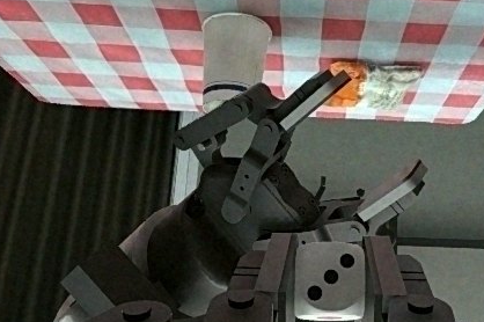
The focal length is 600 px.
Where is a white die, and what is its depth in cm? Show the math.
Location: (343, 297)
Edge pixels: (329, 242), (329, 320)
Apparent size = 320 - 242 = 78 px
Real size ~ 2.0 cm
Distance from the camera = focal length * real size / apparent size = 600 * 2.0 / 78 = 15.4 cm
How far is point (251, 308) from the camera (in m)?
0.11
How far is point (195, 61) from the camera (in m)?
0.68
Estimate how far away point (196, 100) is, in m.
0.79
